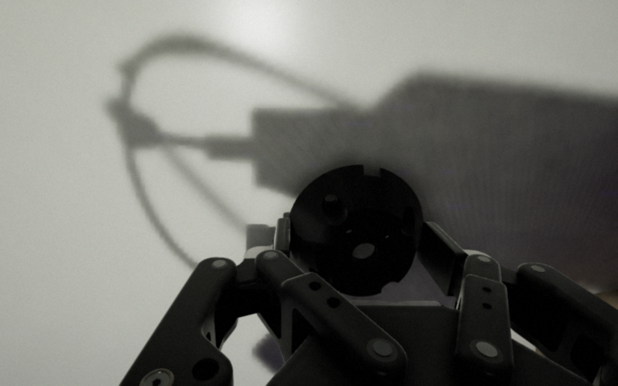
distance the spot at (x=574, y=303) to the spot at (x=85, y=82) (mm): 222
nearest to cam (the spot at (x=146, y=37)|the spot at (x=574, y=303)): spot at (x=574, y=303)
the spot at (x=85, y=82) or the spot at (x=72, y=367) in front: spot at (x=85, y=82)
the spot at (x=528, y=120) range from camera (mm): 166
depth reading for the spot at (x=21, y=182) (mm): 165
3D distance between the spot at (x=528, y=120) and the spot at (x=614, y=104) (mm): 47
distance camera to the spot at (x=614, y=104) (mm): 166
